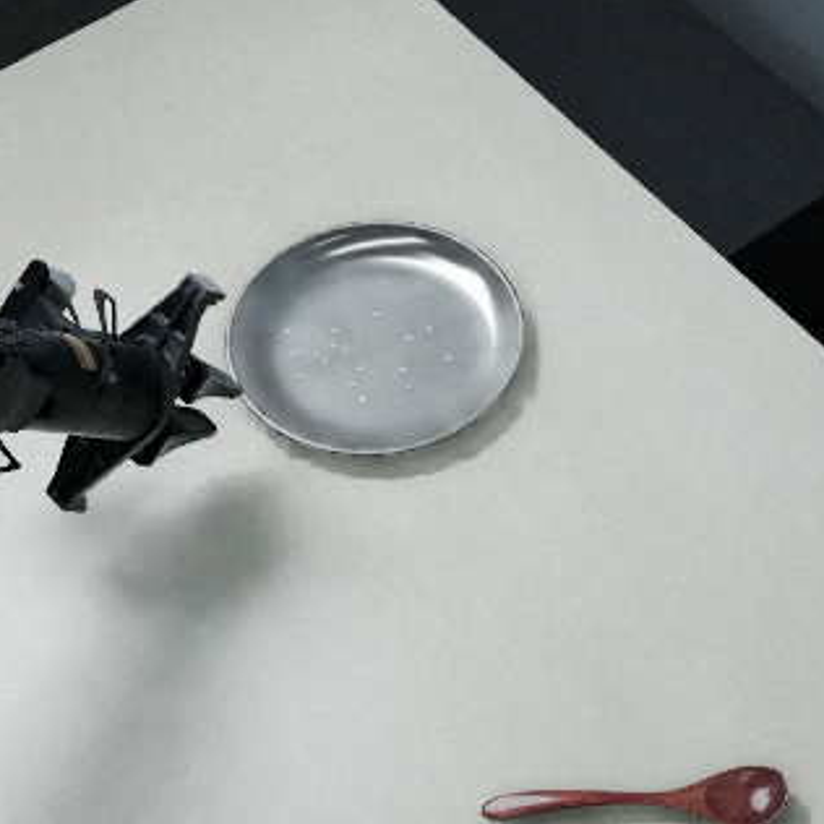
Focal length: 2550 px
The depth at the reddish brown wooden spoon at 752,796 is 1.48 m.
The breadth of the silver metal plate at 350,384 is about 0.20 m.
The distance between the lens and the silver metal plate at 350,384 is 1.68 m.
The segment joining the reddish brown wooden spoon at 752,796 and the silver metal plate at 350,384 has a length of 0.39 m.
